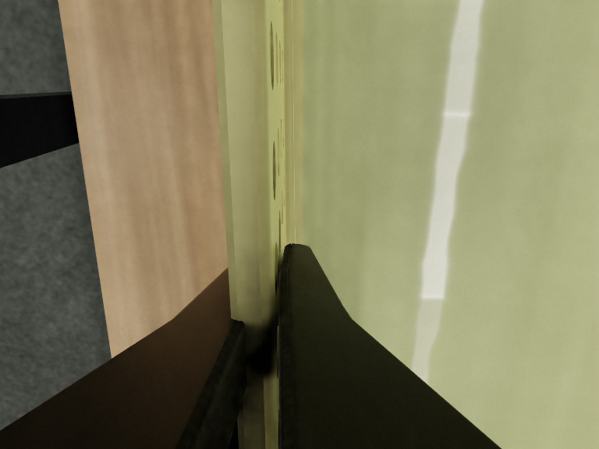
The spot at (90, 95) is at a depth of 147 mm.
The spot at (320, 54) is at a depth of 116 mm.
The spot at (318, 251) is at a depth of 135 mm.
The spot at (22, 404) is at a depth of 906 mm.
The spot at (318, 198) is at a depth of 130 mm.
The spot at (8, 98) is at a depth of 289 mm.
